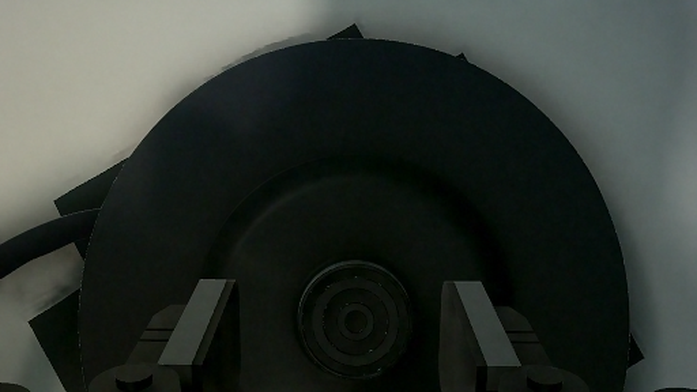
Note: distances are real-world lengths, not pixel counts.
distance between the spot at pixel (449, 170) and the spot at pixel (422, 271): 2.9 cm
the spot at pixel (46, 38) distance from viewpoint: 23.6 cm
camera-to-spot at pixel (595, 207) distance: 21.7 cm
distance from camera to the spot at pixel (422, 271): 20.7 cm
range to the spot at pixel (37, 196): 23.3 cm
the spot at pixel (445, 37) depth from viewpoint: 23.6 cm
